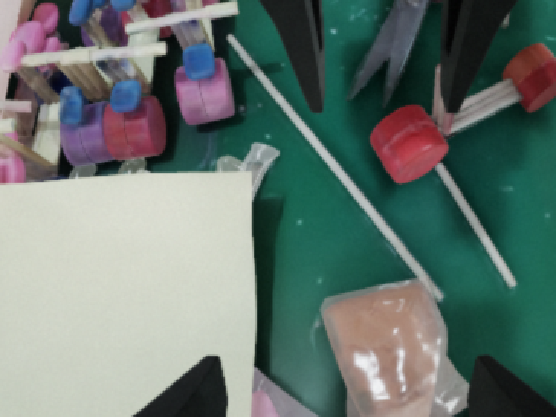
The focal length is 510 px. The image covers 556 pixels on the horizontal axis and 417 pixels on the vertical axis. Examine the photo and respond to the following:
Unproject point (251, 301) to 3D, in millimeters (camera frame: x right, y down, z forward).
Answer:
(-12, 41, 222)

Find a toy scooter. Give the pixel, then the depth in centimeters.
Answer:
(121, 126), 25.1 centimeters

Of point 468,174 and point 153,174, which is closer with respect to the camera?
point 153,174

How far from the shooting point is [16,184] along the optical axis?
0.681 ft

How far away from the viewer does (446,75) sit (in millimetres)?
128

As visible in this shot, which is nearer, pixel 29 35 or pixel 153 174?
pixel 153 174

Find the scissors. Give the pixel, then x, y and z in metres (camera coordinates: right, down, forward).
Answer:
(411,2), at (0.078, -0.123, 0.277)

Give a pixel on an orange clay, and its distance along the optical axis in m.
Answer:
[382, 371], 0.201 m

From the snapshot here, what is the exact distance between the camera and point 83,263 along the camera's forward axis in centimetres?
22.6

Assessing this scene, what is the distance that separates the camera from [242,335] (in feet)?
0.720

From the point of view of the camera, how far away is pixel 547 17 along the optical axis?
0.909 feet

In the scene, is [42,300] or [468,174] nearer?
[42,300]

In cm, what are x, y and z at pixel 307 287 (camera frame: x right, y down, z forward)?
(1.4, 3.8, 24.3)

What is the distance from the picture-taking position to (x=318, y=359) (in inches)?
9.08

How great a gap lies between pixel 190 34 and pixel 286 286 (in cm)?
13.1

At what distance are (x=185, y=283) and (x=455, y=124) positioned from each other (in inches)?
5.93

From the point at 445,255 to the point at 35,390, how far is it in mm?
216

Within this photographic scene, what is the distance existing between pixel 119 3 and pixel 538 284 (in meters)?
0.255

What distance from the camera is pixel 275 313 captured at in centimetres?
24.1

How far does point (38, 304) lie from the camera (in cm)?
22.9
